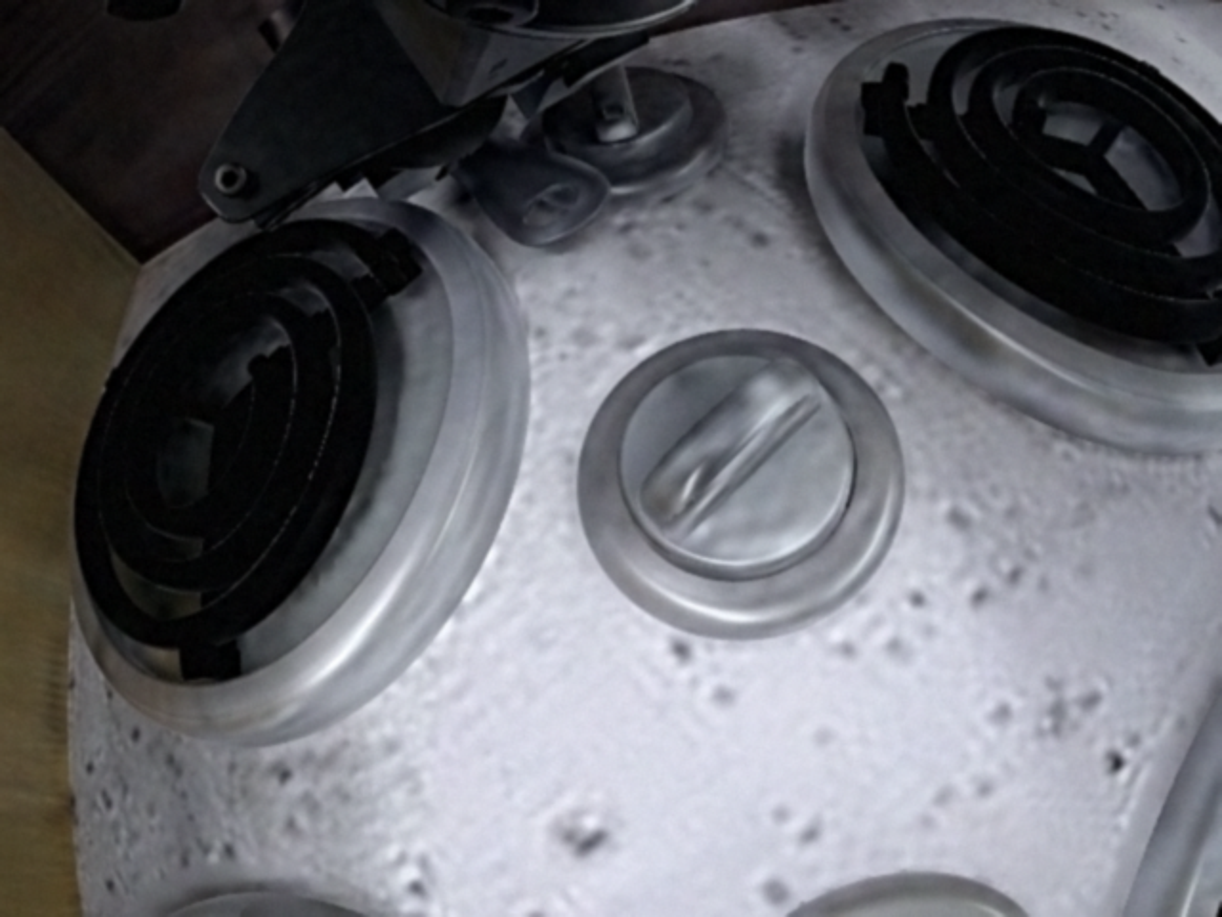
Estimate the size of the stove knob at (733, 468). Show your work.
Physical size ≈ 3.5 cm
Opposite edges: (617, 468), (853, 468)
Apparent size = 853 − 617 = 236 px
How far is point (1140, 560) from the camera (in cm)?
8.0
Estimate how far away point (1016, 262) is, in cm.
9.0
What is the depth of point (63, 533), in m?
0.13
